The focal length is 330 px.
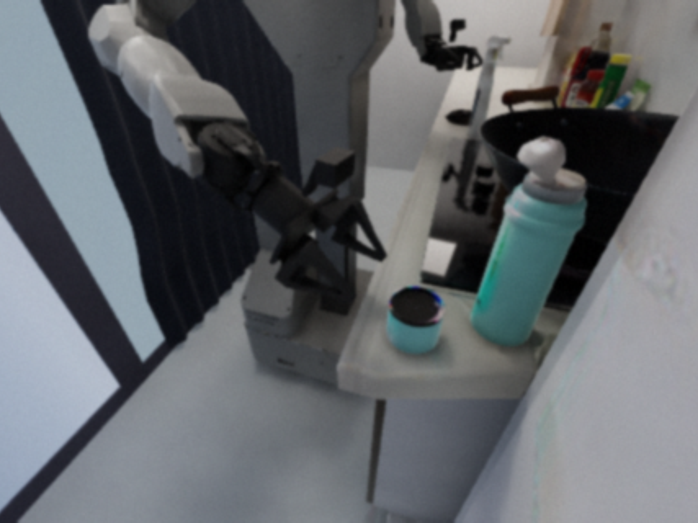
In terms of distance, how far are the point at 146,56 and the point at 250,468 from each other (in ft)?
3.823

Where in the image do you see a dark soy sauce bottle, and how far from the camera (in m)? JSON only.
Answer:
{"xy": [590, 54], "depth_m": 1.216}

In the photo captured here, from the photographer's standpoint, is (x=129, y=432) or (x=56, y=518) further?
(x=129, y=432)

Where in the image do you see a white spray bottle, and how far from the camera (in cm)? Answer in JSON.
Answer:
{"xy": [484, 77], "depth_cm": 97.3}

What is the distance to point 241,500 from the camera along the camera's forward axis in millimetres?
1033

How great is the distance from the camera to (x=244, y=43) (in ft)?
5.078

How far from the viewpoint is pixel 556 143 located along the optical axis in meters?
0.263

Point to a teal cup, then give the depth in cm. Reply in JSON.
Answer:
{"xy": [414, 335], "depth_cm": 36.4}

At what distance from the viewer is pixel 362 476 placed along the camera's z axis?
3.577 ft

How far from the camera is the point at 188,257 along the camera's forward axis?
147.7 cm

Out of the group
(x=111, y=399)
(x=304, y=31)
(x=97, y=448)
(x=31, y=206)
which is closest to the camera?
(x=304, y=31)

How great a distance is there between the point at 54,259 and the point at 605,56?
75.89 inches

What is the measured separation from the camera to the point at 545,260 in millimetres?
320

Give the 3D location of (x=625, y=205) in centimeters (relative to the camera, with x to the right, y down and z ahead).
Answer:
(27.1, -5.5, 32.8)

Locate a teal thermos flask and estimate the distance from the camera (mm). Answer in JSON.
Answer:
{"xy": [530, 237], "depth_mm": 313}

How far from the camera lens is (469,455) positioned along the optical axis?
25.20 inches

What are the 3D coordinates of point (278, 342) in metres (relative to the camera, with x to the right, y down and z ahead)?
(-0.265, 0.305, 1.258)

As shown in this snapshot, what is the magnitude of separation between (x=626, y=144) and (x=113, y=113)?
4.240ft

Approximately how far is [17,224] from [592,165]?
1320 mm

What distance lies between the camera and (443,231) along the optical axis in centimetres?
59.5

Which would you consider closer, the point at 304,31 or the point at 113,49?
the point at 113,49
